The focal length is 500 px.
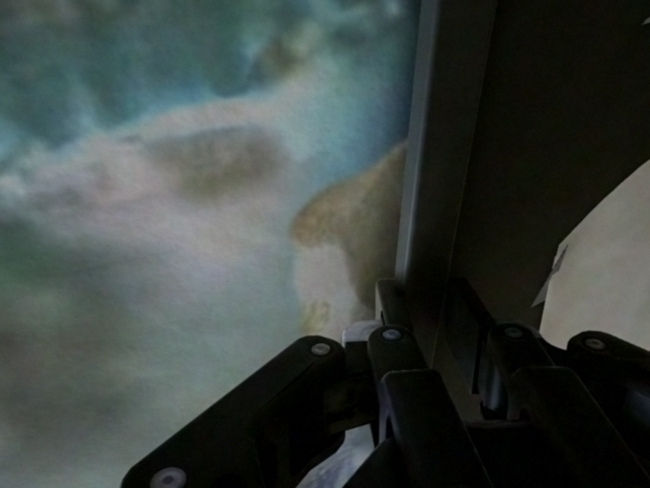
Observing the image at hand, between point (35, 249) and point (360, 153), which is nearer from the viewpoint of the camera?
point (35, 249)

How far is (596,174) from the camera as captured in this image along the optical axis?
0.585 ft

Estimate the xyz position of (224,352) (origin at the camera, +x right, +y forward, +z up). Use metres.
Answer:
(-0.033, 0.168, -0.036)

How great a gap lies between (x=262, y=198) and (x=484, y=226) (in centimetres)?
7.8

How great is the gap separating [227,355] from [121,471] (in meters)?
0.059

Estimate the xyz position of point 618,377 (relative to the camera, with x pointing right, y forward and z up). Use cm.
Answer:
(6.7, 11.1, -3.0)

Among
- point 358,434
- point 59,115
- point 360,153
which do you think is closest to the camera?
point 59,115

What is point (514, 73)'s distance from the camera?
13.9cm

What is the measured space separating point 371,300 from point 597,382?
0.279ft

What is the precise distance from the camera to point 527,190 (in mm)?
169

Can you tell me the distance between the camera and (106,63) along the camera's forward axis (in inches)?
4.19

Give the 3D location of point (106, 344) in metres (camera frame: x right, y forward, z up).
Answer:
(-0.064, 0.150, -0.030)

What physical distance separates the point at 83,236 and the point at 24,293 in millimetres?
23

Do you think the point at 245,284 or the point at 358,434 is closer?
the point at 245,284

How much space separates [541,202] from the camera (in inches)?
6.89

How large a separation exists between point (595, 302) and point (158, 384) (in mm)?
186

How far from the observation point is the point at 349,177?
0.150 meters

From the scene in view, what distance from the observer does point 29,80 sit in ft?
0.340

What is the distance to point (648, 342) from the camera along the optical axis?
0.833ft

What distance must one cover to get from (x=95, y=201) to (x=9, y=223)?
0.064 ft

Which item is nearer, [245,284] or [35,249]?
[35,249]

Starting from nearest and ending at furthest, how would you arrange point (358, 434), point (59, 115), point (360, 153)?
point (59, 115), point (360, 153), point (358, 434)

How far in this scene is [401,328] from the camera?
0.126 metres
